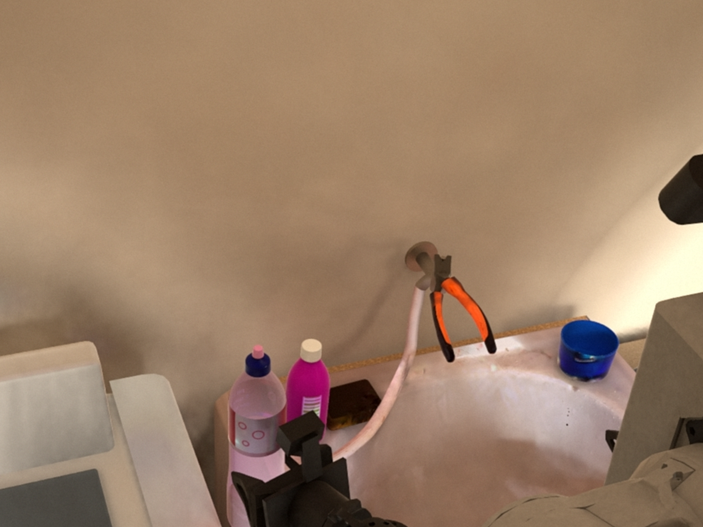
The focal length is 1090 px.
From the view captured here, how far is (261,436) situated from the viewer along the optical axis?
1133 millimetres

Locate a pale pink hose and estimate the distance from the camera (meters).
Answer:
(378, 421), 1.631 meters

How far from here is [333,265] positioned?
1.664 m

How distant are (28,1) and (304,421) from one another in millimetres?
592

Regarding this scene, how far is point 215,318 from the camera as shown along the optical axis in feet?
5.380

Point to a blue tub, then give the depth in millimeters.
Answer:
(584,357), 1768 millimeters

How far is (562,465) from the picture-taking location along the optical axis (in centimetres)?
183.0

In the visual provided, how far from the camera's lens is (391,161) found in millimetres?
1589

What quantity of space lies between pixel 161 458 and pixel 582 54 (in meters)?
0.831

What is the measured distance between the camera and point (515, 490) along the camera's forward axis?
6.062 feet

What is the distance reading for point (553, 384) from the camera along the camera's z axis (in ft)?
5.915

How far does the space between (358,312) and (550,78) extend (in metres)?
0.469

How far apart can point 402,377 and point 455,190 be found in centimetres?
29.8

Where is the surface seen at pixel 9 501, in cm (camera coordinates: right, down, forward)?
(-40.9, 28.5, 130.9)

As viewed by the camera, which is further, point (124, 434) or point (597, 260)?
point (597, 260)

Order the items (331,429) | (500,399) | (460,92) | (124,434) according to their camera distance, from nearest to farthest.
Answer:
(124,434), (460,92), (331,429), (500,399)

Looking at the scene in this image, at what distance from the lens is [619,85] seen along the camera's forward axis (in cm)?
166.5

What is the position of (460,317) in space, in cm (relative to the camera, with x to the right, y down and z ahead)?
(18.3, 9.0, 183.1)
